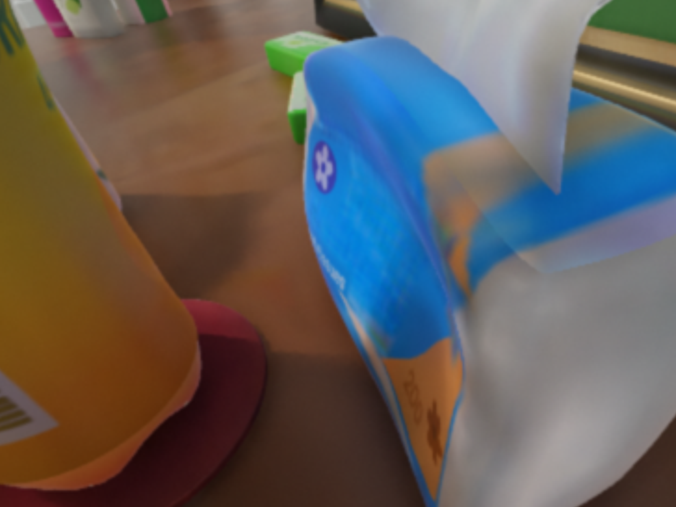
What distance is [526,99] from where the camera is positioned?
0.06 metres

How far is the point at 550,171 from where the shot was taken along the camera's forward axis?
0.185ft

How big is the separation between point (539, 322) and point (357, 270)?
0.298ft

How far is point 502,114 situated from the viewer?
0.07m

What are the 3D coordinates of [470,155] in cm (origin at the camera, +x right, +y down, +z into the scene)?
(2.4, -1.6, 6.9)

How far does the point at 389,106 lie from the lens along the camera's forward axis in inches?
3.36

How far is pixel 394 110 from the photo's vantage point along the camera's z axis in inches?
3.30

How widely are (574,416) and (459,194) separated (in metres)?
0.04

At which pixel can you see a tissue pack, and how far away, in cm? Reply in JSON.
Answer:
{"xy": [519, 324], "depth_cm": 4.6}

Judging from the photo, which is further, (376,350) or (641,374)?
(376,350)

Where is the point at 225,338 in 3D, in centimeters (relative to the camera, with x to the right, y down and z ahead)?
(-3.9, 3.4, 15.9)

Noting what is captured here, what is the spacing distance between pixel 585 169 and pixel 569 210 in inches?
0.43

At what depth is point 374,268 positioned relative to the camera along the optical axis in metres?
0.12

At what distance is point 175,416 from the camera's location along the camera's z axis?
13.6cm

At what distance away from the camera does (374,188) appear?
12.0 cm

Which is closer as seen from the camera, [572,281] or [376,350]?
[572,281]

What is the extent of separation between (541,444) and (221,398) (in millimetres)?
107
